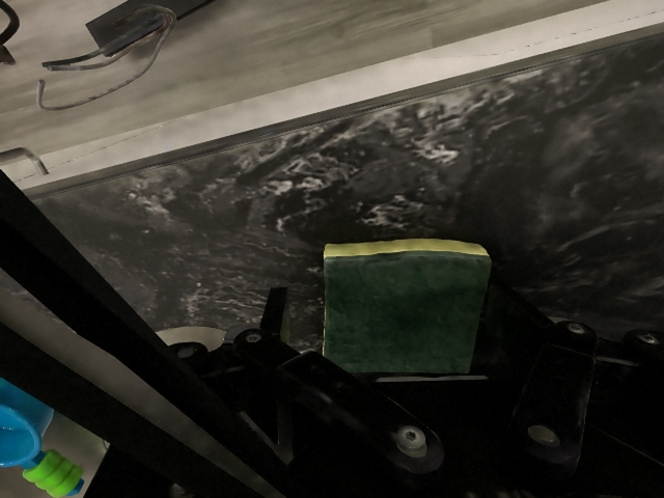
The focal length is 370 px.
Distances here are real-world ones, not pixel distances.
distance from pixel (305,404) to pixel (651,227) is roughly 19.4 centimetres
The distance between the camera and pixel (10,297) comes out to 3.0 centimetres.
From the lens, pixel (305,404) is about 8.4 centimetres away.
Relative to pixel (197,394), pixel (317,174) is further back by 12.0 centimetres.
